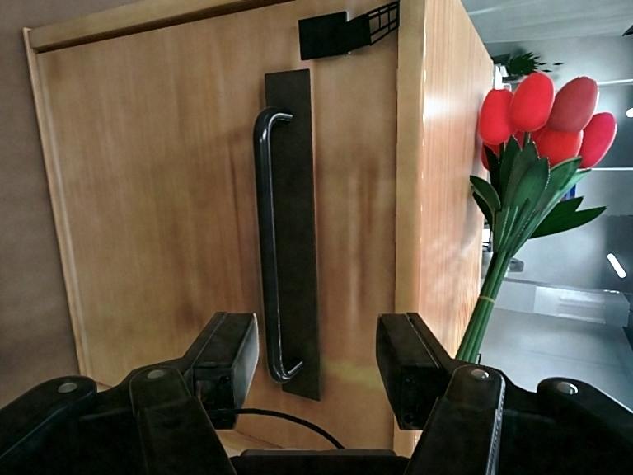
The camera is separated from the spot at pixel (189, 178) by 0.292 metres.
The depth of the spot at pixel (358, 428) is 0.269 metres.
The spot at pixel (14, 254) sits 0.346 metres from the camera.
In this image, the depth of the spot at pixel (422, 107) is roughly 0.205 metres.
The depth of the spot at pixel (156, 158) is 0.303 metres.
